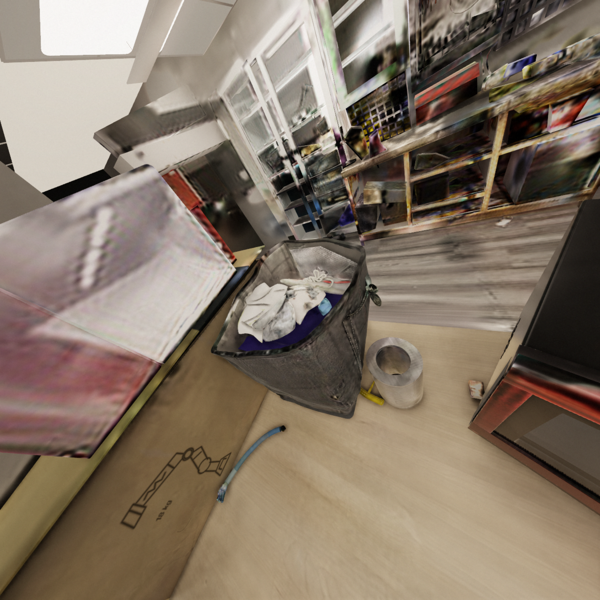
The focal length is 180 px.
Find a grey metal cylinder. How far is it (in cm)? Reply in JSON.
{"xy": [410, 368], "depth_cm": 33.4}
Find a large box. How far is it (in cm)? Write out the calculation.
Location: (138, 263)
Opposite edges: (63, 317), (168, 185)
Apparent size = sqrt((168 - 63)^2 + (317 - 185)^2) = 169 px
Actual size ≈ 28.7 cm
Depth = focal length * actual size / apparent size = 180 * 28.7 / 169 = 30.6 cm
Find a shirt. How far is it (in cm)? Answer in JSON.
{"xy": [257, 321], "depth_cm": 40.4}
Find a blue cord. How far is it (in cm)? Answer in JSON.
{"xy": [221, 494], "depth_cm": 44.9}
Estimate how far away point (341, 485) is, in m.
0.381
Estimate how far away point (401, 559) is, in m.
0.294
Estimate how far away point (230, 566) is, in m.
0.373
